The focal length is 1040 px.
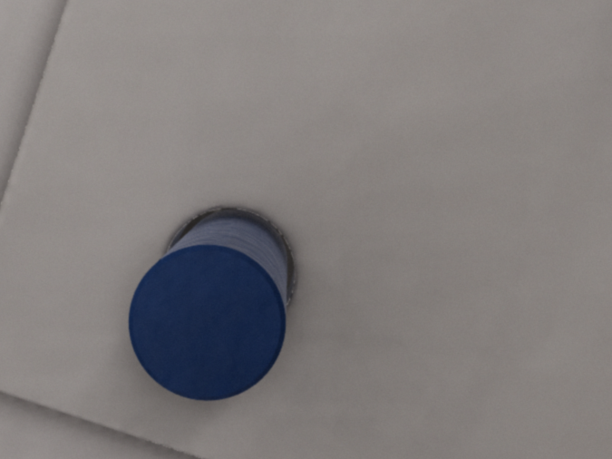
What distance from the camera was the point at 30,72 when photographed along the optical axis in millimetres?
147

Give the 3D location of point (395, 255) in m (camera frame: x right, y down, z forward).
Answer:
(0.012, 0.003, 0.137)

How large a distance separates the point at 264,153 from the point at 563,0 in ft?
0.143

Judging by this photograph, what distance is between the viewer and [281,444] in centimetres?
13.9

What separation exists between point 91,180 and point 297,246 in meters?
0.028

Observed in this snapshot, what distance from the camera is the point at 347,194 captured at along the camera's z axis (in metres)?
0.136

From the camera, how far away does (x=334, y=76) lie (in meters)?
0.134

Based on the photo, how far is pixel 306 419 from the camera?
0.454 feet

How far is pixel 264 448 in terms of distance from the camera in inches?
5.46

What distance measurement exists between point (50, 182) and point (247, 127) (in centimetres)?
2.7

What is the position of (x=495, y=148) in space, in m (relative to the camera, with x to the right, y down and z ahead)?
(0.025, -0.011, 0.135)

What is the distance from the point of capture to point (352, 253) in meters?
0.136

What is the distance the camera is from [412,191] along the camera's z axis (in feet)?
0.446

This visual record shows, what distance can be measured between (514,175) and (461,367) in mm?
26

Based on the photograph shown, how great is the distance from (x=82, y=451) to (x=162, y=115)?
0.052 metres

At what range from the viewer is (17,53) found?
147 millimetres

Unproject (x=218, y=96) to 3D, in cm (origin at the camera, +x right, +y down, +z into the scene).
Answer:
(-1.1, -1.7, 13.4)
